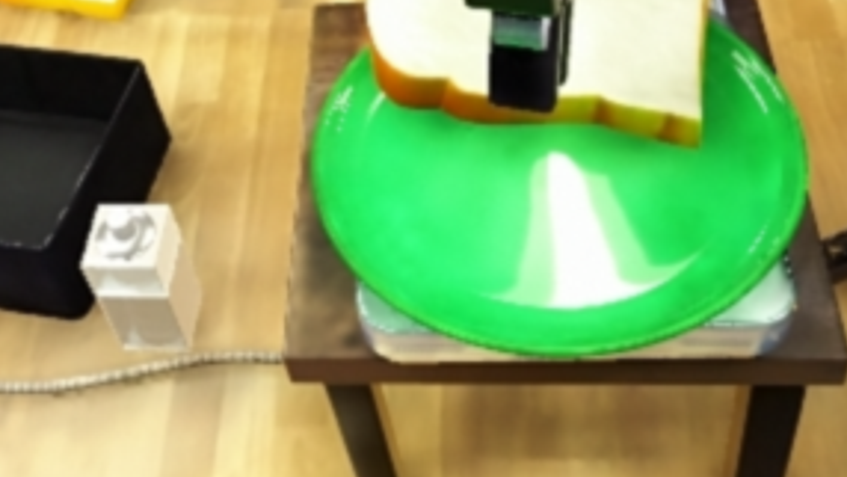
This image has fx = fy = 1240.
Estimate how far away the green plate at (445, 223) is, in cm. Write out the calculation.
Real size ~ 17.1 cm
Edge pixels: (320, 213), (808, 175)
Apparent size = sqrt((808 - 320)**2 + (213 - 175)**2) = 489 px
Depth = focal length * real size / apparent size = 1240 * 17.1 / 489 = 43.4 cm
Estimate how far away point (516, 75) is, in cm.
39.7
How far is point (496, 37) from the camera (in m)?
0.38
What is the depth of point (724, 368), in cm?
43.3
